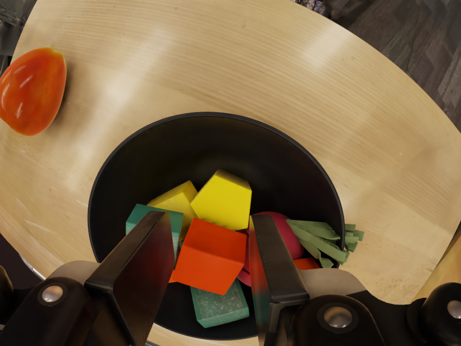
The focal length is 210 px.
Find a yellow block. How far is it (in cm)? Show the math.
Position in the image: (225, 194)
Edges: (200, 189), (249, 210)
Apparent size = √((249 - 200)² + (210 - 189)²) = 53 px
Real size ≈ 3.4 cm
Distance = focal length · real size / apparent size = 210 · 3.4 / 53 = 13.5 cm
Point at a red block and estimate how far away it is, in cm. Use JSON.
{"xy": [201, 263], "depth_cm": 11.0}
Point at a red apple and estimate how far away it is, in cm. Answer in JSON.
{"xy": [32, 109], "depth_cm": 11.5}
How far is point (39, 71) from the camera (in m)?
0.112
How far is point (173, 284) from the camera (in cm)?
17.0
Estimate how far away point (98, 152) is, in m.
0.176
